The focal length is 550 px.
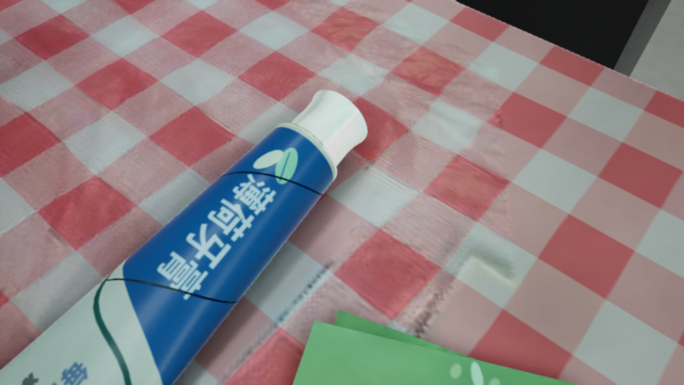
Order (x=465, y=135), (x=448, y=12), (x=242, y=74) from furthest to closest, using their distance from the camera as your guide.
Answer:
(x=448, y=12) > (x=242, y=74) > (x=465, y=135)

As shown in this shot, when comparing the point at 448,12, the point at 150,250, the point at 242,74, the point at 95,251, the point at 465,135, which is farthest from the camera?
the point at 448,12

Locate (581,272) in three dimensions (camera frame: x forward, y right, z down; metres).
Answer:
(0.235, 0.101, 0.034)

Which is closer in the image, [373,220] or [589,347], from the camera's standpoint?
[589,347]

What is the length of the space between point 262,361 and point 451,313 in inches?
3.00

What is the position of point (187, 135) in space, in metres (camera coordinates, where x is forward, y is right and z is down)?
(0.279, -0.078, -0.029)

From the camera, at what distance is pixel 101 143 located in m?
0.28

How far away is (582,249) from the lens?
0.793ft

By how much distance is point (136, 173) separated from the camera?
10.36 inches

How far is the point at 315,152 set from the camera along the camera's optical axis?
232 mm

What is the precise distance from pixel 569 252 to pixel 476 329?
5.8 cm

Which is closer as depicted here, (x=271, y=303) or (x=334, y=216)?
(x=271, y=303)

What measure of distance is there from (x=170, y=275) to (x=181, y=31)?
0.18 m

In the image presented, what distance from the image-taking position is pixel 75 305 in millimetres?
205

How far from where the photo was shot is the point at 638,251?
24.2 centimetres

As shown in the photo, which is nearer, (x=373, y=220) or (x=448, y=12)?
(x=373, y=220)

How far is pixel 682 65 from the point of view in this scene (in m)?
1.46

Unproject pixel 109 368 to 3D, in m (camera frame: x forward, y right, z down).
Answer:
(0.187, -0.079, 0.060)

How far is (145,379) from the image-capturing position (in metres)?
0.19

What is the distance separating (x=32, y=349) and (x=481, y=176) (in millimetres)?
200

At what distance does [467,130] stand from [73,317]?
7.82 inches

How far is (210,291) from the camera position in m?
0.20

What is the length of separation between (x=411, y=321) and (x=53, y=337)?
0.432 ft
